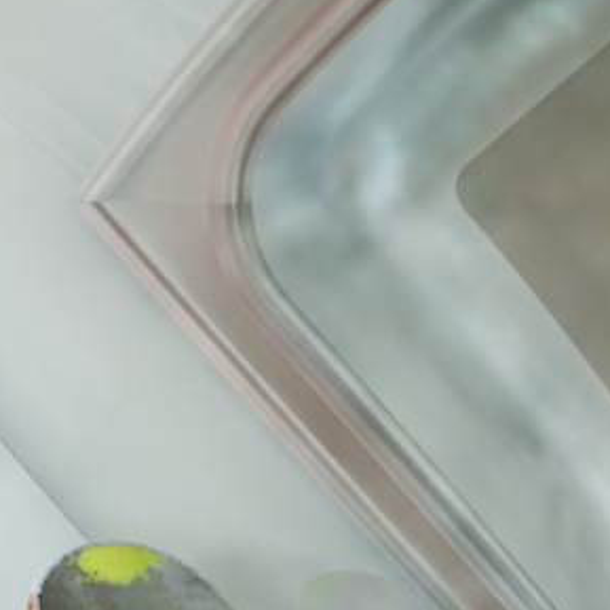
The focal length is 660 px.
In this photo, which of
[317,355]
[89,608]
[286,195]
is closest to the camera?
[89,608]

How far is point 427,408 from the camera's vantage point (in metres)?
0.241

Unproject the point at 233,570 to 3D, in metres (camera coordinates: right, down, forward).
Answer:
(-0.029, 0.109, 0.254)

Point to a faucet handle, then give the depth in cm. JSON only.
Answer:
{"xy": [123, 577], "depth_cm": 16.1}

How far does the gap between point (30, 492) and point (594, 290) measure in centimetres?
27.5

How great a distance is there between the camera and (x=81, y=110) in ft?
0.715

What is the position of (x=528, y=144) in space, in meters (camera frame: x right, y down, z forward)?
(0.098, -0.072, 0.275)

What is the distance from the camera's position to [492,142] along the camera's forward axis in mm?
281

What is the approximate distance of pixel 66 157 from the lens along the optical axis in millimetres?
226

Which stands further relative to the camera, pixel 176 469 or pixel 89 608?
pixel 176 469

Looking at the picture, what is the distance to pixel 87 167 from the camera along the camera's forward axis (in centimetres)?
22.4

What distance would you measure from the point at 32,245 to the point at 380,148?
15.2cm

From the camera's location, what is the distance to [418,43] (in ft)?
0.769

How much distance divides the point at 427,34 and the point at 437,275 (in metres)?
0.110

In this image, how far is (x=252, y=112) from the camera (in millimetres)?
197

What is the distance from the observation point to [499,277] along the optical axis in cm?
29.6

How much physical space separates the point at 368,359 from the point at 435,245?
0.291 ft
